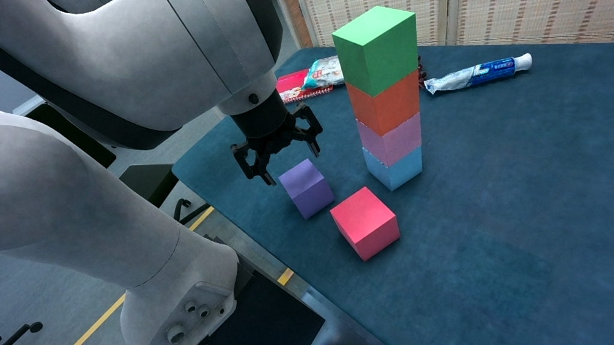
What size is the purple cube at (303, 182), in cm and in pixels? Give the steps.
Real size ≈ 9.8 cm
Endpoints: (293, 167), (321, 208)
Size in pixels = √((321 - 293)² + (208 - 167)²) = 50 px
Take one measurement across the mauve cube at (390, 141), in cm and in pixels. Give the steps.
Real size ≈ 9.6 cm
Endpoints: (362, 144), (420, 138)
Size in pixels = √((420 - 362)² + (144 - 138)²) = 58 px
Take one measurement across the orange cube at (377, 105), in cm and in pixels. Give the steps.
Real size ≈ 9.5 cm
Endpoints: (353, 110), (419, 99)
Size in pixels = √((419 - 353)² + (110 - 99)²) = 67 px
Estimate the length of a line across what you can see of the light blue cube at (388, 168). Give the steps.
Real size ≈ 9.8 cm
Endpoints: (368, 169), (422, 167)
Size in pixels = √((422 - 368)² + (169 - 167)²) = 54 px
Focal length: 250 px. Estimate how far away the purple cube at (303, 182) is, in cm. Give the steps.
Depth = focal length × real size / size in pixels = 250 × 9.8 / 50 = 49.0 cm
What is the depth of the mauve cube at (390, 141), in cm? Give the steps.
Depth = focal length × real size / size in pixels = 250 × 9.6 / 58 = 41.4 cm
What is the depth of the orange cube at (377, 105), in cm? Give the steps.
Depth = focal length × real size / size in pixels = 250 × 9.5 / 67 = 35.4 cm
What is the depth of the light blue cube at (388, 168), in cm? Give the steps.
Depth = focal length × real size / size in pixels = 250 × 9.8 / 54 = 45.4 cm
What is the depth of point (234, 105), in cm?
30.5
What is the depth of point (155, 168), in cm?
137.8
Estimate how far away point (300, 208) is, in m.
0.464
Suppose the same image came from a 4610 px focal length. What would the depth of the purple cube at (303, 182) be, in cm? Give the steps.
Depth = focal length × real size / size in pixels = 4610 × 9.8 / 50 = 903.6 cm
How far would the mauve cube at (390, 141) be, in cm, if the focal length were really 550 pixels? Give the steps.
Depth = focal length × real size / size in pixels = 550 × 9.6 / 58 = 91.0 cm
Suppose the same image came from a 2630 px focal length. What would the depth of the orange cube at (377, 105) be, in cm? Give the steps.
Depth = focal length × real size / size in pixels = 2630 × 9.5 / 67 = 372.9 cm
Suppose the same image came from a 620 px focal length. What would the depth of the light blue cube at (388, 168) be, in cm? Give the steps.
Depth = focal length × real size / size in pixels = 620 × 9.8 / 54 = 112.5 cm
